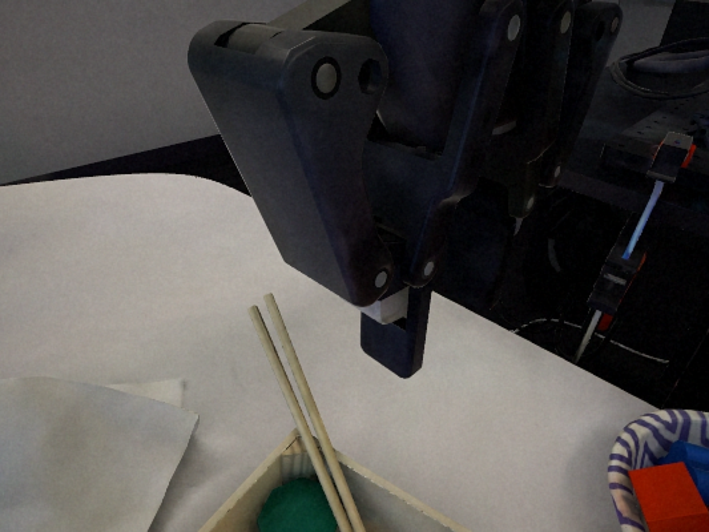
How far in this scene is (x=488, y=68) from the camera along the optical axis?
0.097 meters

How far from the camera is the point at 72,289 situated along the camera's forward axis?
1.460ft

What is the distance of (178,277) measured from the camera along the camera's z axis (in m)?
0.467

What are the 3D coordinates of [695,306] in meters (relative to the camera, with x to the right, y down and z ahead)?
(1.264, 0.151, 1.701)

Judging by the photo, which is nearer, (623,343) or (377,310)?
(377,310)

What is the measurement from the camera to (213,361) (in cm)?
37.9

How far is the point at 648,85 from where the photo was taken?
62.5 cm

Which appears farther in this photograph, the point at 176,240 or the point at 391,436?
the point at 176,240

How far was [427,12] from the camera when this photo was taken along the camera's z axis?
3.45 inches

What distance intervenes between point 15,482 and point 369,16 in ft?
0.949

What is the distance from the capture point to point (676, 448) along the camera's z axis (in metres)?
0.285

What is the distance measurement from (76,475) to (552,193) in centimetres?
142.6

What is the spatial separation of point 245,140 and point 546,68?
78 mm

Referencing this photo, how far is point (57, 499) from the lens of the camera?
25.7cm

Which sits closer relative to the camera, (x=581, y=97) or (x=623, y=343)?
(x=581, y=97)

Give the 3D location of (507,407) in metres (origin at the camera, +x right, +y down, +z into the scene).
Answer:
(0.115, 0.106, 0.351)

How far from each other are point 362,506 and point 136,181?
531 mm

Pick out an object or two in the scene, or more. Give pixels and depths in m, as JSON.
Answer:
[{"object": "chopstick", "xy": [339, 510], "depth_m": 0.231}, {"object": "red cube", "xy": [665, 487], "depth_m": 0.244}]
